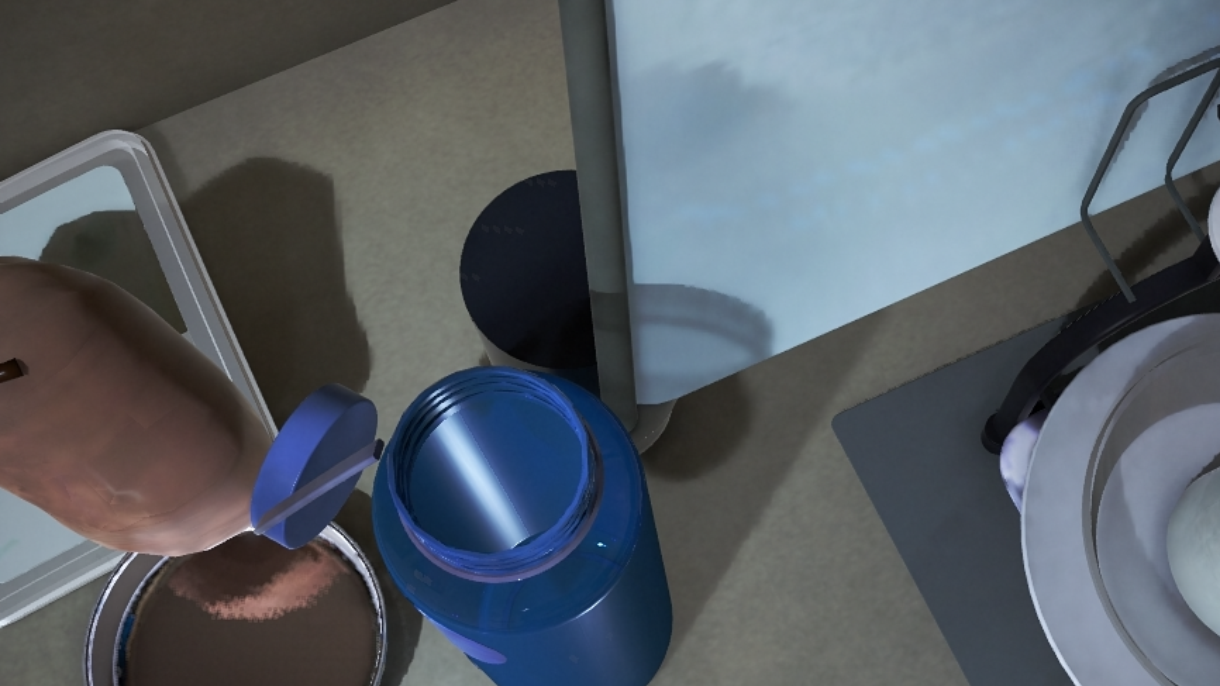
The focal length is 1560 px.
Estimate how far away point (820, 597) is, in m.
0.751
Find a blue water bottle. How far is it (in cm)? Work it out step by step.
Pixel: (486, 506)
Opposite edges: (312, 392), (671, 622)
Apparent span = √((671 − 312)² + (622 − 392)²) = 426 px
Real span ≈ 17.6 cm
Depth = focal length × real span ÷ apparent span = 1560 × 17.6 ÷ 426 = 64.5 cm
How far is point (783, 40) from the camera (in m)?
0.510
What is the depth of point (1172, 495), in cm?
67.2
